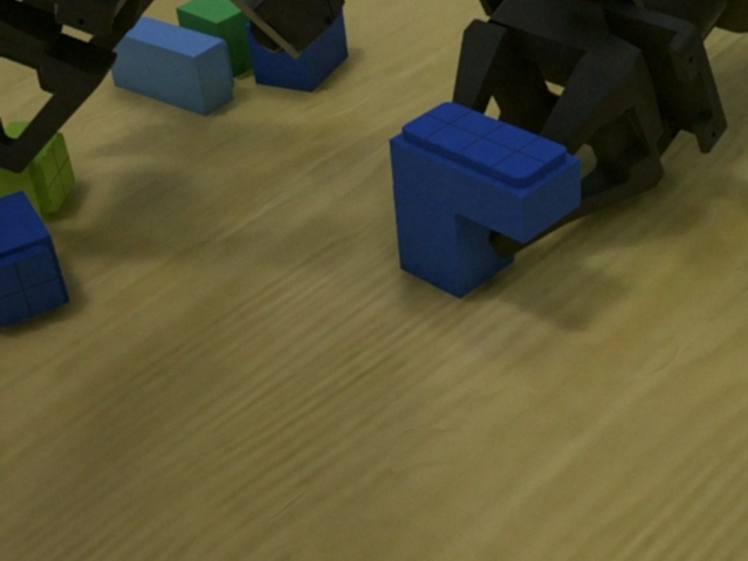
Ignore everything else; how wide is the blue toy brick located at (467, 149)? approx. 0.037 metres
Okay, and how long is the blue toy brick located at (467, 149)? approx. 0.068 metres
How far is the light blue brick located at (182, 75) to the blue toy brick located at (467, 149)? approx. 0.210 metres
depth of the blue toy brick located at (467, 149) approx. 0.476 metres
